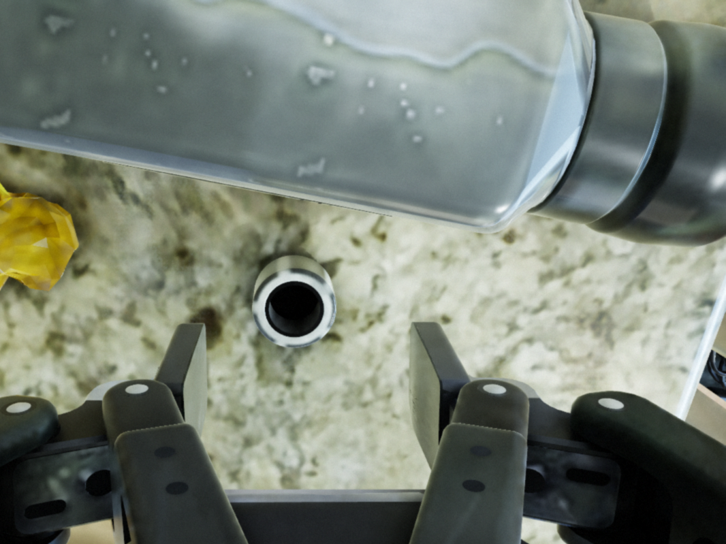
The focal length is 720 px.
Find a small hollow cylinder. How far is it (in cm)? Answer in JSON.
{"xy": [292, 303], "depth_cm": 20.8}
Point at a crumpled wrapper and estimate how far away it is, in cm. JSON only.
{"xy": [44, 232], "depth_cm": 19.2}
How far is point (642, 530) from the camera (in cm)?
12.2
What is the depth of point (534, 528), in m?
0.235
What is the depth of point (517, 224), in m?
0.206
